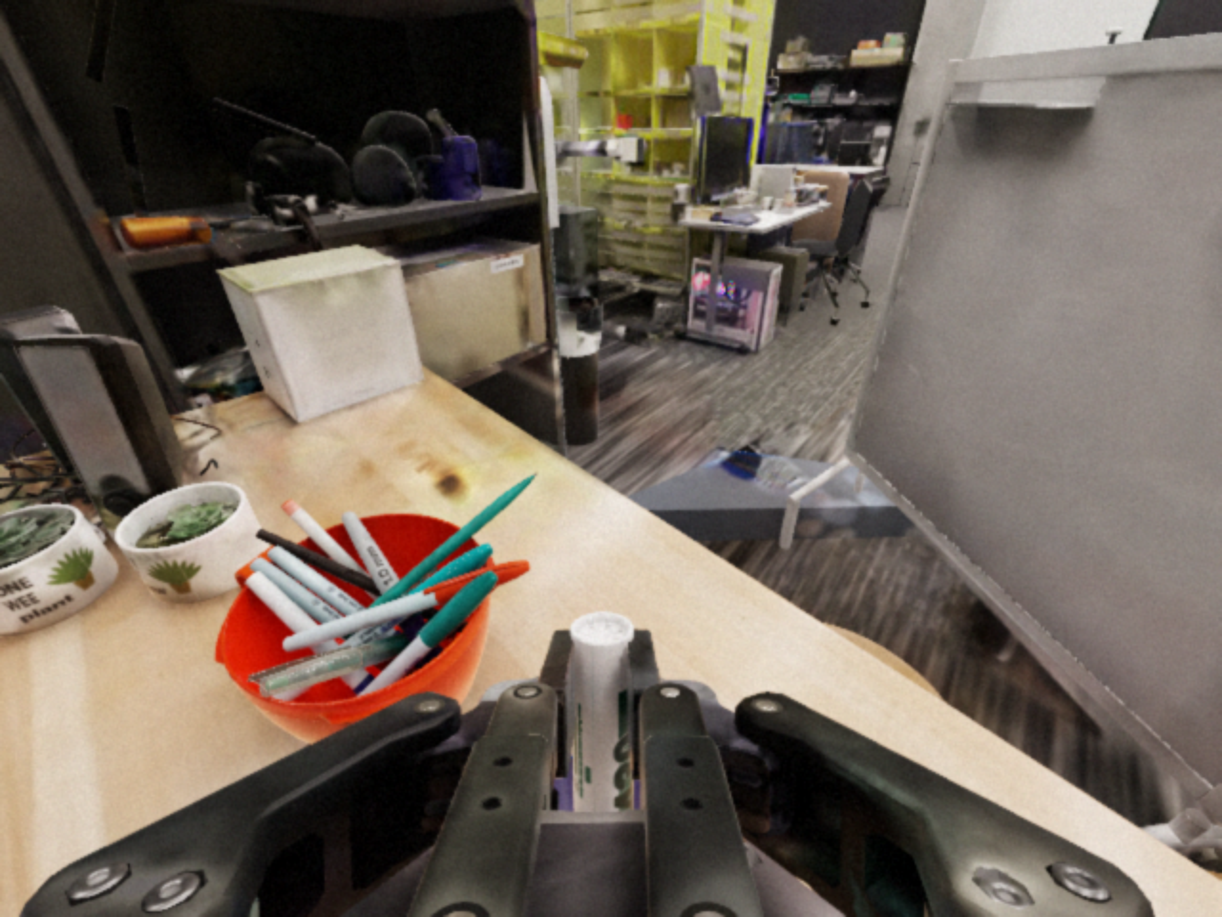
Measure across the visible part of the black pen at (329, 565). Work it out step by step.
Real span ≈ 7.7 cm
Edges: (257, 531), (378, 589)
Span in the image = √((378 - 257)² + (589 - 531)²) = 134 px
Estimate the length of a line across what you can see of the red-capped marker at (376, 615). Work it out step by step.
Real span ≈ 8.6 cm
Edges: (282, 647), (434, 596)
Span in the image = √((434 - 282)² + (647 - 596)²) = 160 px
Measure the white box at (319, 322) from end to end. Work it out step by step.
Real span ≈ 18.8 cm
Edges: (306, 254), (337, 410)
Span in the image = √((337 - 306)² + (410 - 254)²) = 159 px
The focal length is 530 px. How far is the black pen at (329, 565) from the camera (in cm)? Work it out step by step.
Distance from the camera = focal length × real span / span in the image = 530 × 7.7 / 134 = 30.5 cm
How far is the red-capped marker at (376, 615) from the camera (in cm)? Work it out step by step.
Distance from the camera = focal length × real span / span in the image = 530 × 8.6 / 160 = 28.5 cm
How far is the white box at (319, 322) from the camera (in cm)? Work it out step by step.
Distance from the camera = focal length × real span / span in the image = 530 × 18.8 / 159 = 62.7 cm
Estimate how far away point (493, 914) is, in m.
0.054
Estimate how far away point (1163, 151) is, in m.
0.903
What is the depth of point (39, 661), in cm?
35.4
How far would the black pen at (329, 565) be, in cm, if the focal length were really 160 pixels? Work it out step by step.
Distance from the camera = focal length × real span / span in the image = 160 × 7.7 / 134 = 9.2 cm
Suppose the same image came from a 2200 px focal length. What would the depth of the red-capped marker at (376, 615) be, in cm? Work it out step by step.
Distance from the camera = focal length × real span / span in the image = 2200 × 8.6 / 160 = 118.2 cm
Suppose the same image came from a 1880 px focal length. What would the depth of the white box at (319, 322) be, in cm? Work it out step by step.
Distance from the camera = focal length × real span / span in the image = 1880 × 18.8 / 159 = 222.3 cm
